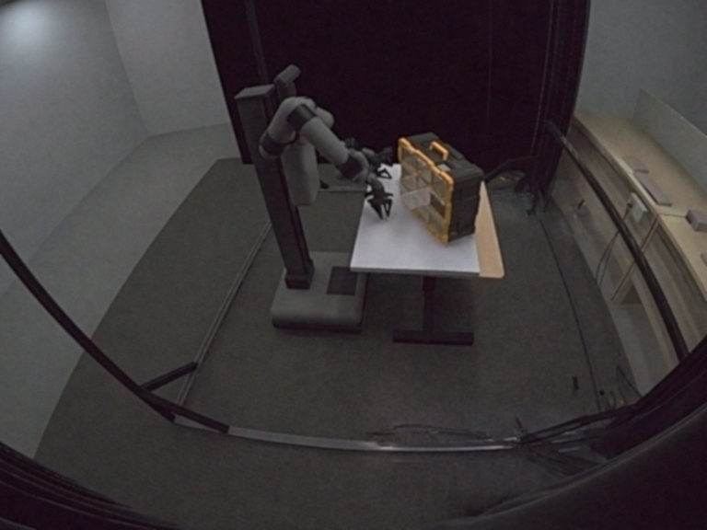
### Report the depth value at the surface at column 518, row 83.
Approximately 2.31 metres.

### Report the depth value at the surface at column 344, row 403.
Approximately 1.57 metres.

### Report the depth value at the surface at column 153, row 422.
Approximately 1.52 metres.

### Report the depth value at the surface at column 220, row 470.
Approximately 1.35 metres.

